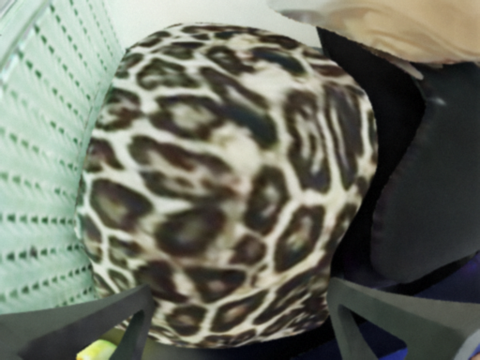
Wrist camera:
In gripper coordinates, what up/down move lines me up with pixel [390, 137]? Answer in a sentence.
Go 78 mm up.
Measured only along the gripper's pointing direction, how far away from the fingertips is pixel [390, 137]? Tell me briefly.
19 mm along the approach axis.
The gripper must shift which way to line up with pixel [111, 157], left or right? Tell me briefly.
Left.
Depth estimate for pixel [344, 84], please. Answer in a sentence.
The camera is 97 mm from pixel [344, 84].
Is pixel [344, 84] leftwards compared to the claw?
no
